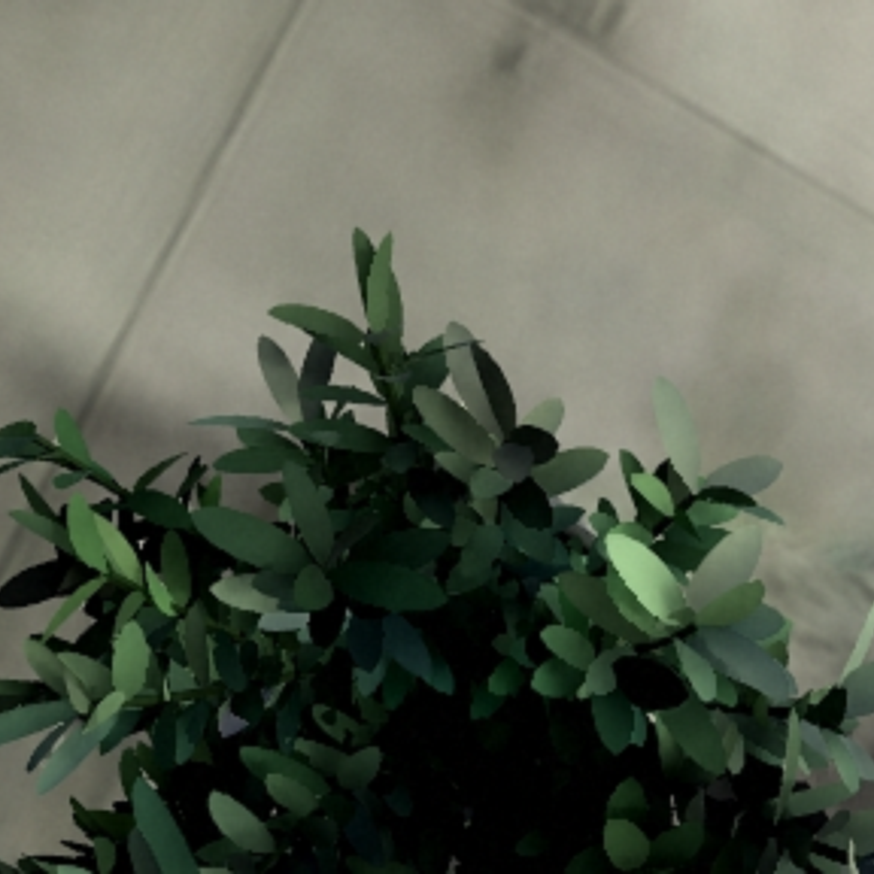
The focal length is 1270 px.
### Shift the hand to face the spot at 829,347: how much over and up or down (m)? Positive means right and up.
+0.076, +0.051

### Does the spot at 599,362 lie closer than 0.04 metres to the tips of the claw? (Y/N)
N

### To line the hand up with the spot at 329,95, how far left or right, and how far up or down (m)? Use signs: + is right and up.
-0.027, +0.101

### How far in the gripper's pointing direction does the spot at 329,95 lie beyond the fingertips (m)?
0.083

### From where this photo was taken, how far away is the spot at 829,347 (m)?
0.263

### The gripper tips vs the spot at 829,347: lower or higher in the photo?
lower

